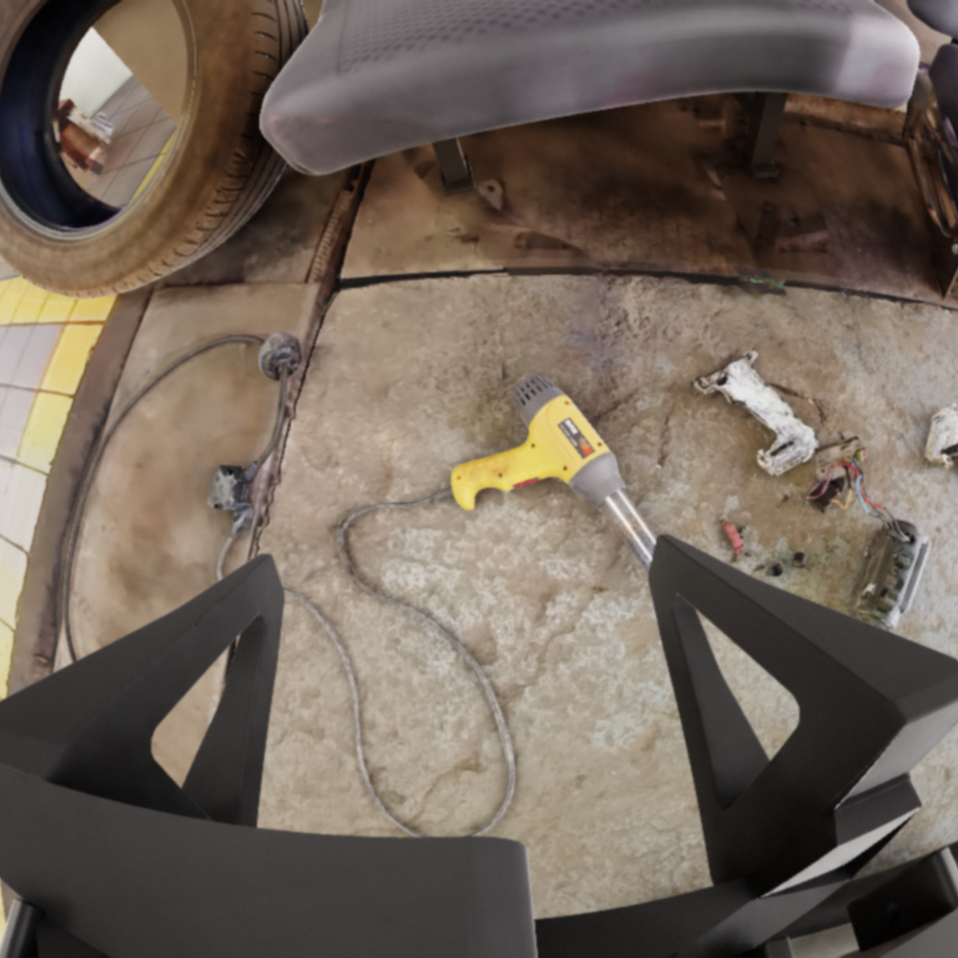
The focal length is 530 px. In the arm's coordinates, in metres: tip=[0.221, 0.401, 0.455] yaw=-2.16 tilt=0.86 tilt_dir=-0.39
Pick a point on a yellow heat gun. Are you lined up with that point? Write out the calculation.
Yellow heat gun: pixel (599, 480)
Where the gripper would land if lowered vertically: (560, 606)
Gap right in the image ≈ 0.054 m
Gap up in the image ≈ 0.122 m
Image right, in the arm's axes = (cos(yaw), sin(yaw)) = (cos(-2.16), sin(-2.16)) = (-0.556, -0.831)
Image up, in the arm's axes = (-sin(yaw), cos(yaw)) = (0.831, -0.556)
Move = gap right · image right + gap up · image up = 0.054 · (-0.556, -0.831) + 0.122 · (0.831, -0.556) = (0.071, -0.113) m
Goal = tip + move = (0.221, 0.401) + (0.071, -0.113) = (0.292, 0.288) m
Distance to move = √(0.071² + (-0.113)²) = 0.133 m
Lined up (within 0.02 m)? 0.133 ≥ 0.02, so no
